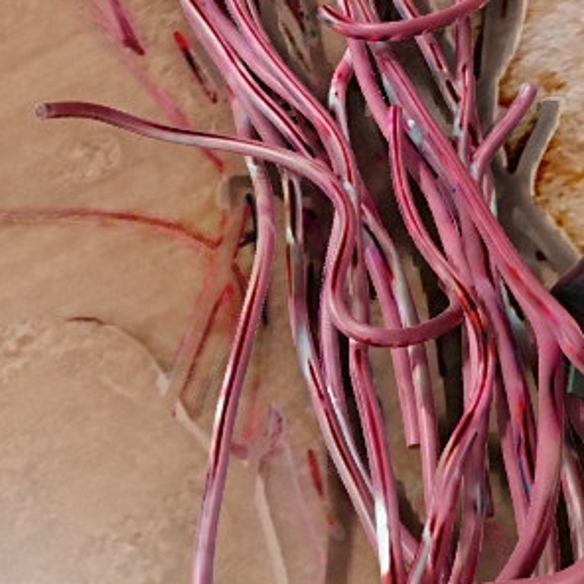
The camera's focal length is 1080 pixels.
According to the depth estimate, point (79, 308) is 254mm from the camera.
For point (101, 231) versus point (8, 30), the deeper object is point (8, 30).
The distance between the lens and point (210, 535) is 190mm.
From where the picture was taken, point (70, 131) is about 281mm away.
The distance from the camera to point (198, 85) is 278mm.
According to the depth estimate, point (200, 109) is 274mm from the camera.
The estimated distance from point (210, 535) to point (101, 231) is 99mm.
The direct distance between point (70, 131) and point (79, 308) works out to 54mm.
